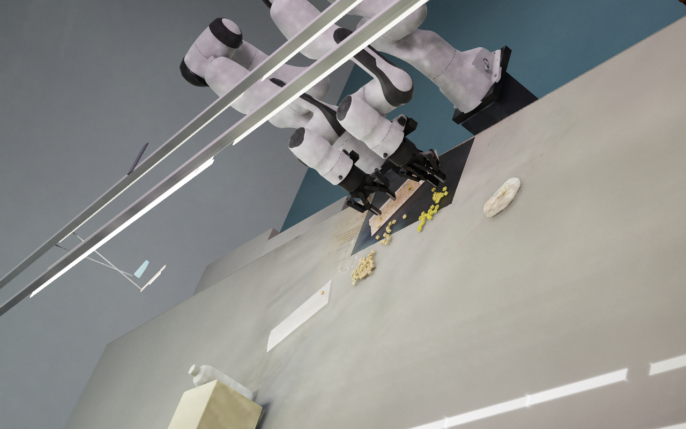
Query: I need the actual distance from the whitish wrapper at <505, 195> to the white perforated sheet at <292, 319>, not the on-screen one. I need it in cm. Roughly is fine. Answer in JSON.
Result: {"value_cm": 92}
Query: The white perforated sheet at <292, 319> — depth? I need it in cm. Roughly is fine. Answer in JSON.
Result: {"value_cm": 333}
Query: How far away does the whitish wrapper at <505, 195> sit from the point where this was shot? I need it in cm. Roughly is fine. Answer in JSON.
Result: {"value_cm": 268}
